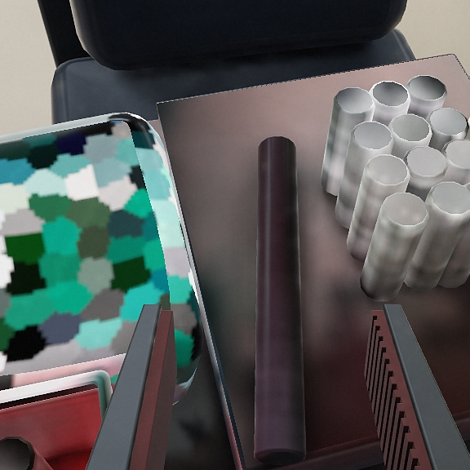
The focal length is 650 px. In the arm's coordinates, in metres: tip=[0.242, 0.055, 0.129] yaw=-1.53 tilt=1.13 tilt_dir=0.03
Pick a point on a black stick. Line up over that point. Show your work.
Black stick: pixel (289, 421)
Going straight down, the gripper lands at: (265, 403)
Offset right in the picture ≈ 0.007 m
Offset up in the picture ≈ -0.006 m
Picture right, in the arm's axes = (cos(yaw), sin(yaw)) = (cos(-1.53), sin(-1.53)) = (0.041, -0.999)
Picture up, in the arm's axes = (-sin(yaw), cos(yaw)) = (0.999, 0.041)
Move = offset right · picture right + offset up · picture up = 0.007 · (0.041, -0.999) + (-0.006) · (0.999, 0.041) = (-0.006, -0.007) m
Target = tip + move = (0.242, 0.055) + (-0.006, -0.007) = (0.236, 0.048) m
Length of the move = √((-0.006)² + (-0.007)²) = 0.009 m
Lined up already (within 0.02 m)? 0.009 < 0.02, so yes
